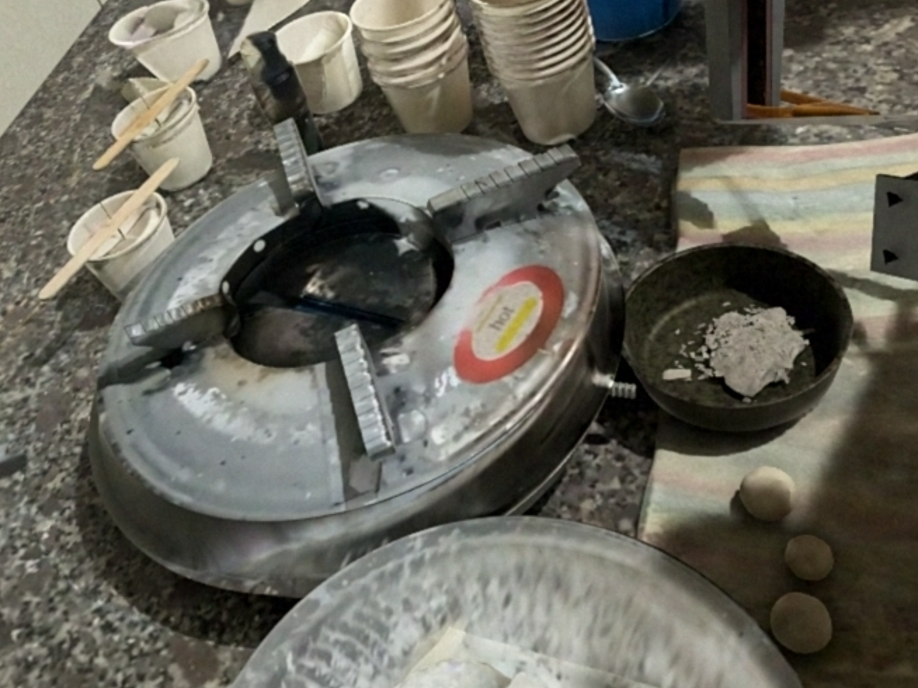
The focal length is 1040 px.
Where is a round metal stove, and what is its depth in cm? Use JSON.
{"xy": [364, 294], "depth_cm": 43.8}
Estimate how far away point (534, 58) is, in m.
0.522
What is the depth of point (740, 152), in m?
0.503
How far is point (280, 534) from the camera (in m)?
0.369
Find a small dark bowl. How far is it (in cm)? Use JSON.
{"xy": [694, 292], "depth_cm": 44.2}
